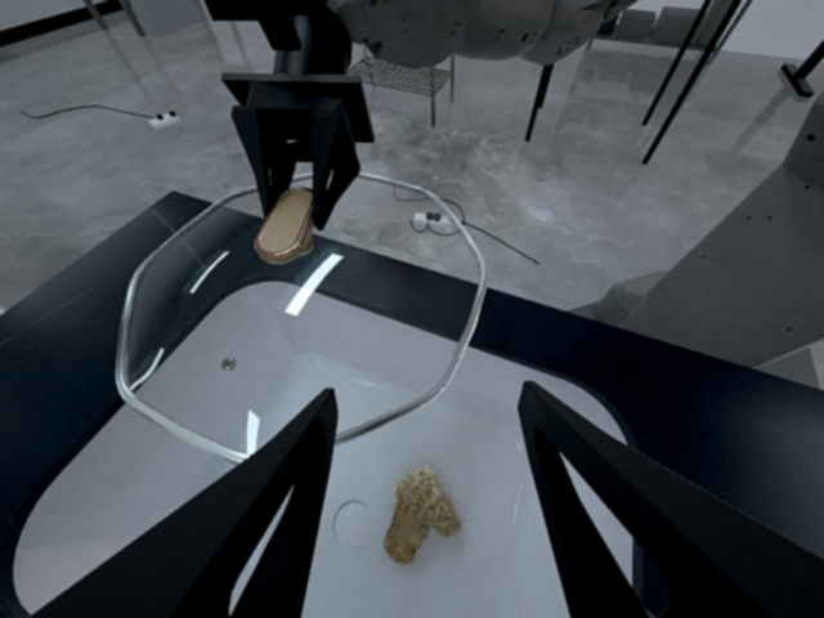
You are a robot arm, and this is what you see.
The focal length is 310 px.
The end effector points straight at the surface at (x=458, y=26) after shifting 4.6 cm to the right and 17.6 cm up.
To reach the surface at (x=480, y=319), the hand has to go right.
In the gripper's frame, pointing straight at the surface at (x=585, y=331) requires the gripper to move down.
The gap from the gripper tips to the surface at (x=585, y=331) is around 27.3 cm.
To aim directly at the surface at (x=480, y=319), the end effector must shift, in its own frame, down.
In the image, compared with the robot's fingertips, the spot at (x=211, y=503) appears lower.
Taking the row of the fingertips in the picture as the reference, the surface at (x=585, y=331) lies above it.
